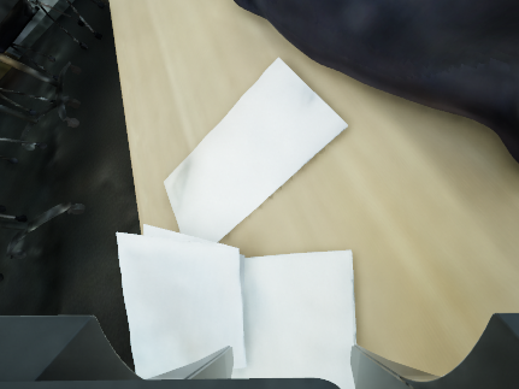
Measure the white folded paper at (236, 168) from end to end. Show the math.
True size ≈ 19.3 cm
Opposite edges: (179, 228), (312, 91)
Apparent size = √((312 - 179)² + (228 - 91)²) = 191 px
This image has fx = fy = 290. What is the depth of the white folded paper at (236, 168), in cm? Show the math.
Depth = focal length · true size / apparent size = 290 · 19.3 / 191 = 29.3 cm
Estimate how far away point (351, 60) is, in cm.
23.6
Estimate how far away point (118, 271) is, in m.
1.461
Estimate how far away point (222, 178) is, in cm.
28.9
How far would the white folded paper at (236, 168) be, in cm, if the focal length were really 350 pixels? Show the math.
Depth = focal length · true size / apparent size = 350 · 19.3 / 191 = 35.4 cm
